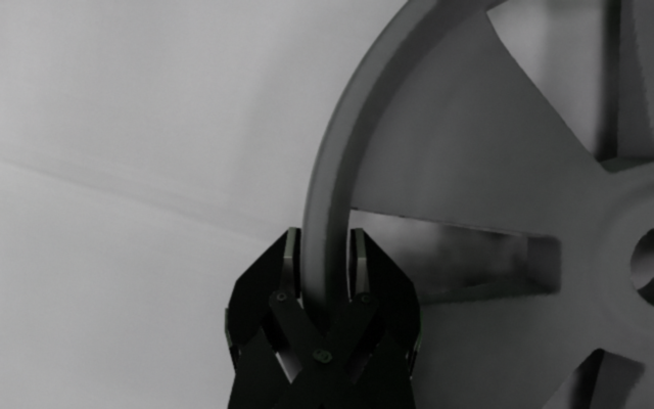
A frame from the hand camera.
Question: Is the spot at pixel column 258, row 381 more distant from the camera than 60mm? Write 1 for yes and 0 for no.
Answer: 1

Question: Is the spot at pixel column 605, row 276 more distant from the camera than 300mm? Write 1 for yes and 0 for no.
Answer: 0

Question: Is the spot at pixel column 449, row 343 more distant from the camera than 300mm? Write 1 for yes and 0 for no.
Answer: 0

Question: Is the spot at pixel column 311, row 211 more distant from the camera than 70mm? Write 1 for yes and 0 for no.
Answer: 1

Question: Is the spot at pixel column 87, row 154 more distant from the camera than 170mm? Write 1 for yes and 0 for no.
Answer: 1

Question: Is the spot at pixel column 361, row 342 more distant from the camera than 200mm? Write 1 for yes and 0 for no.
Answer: 0

